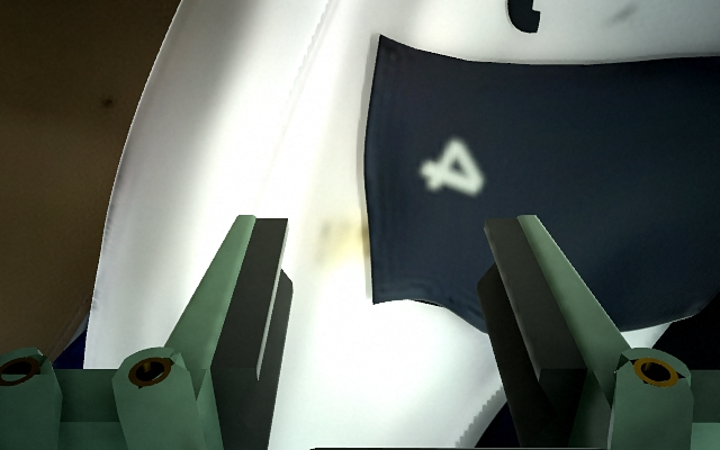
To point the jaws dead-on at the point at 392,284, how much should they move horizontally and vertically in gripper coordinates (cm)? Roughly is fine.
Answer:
The gripper should go 1 cm right and 8 cm down.
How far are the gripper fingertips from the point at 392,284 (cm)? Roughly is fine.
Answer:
12 cm, roughly.
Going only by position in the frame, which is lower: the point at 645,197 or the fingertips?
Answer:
In the frame, the fingertips appear lower than the point at 645,197.
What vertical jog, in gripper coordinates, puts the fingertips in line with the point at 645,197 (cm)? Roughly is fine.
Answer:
Move the gripper 5 cm down.
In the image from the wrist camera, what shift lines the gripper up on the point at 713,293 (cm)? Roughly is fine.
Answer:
Translate 18 cm right and 11 cm down.
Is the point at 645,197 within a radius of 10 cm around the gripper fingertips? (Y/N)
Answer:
N
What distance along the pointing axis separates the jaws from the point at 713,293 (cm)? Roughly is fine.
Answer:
The point at 713,293: 13 cm.
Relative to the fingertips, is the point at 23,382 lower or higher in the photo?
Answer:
In the photo, the point at 23,382 appears lower than the fingertips.
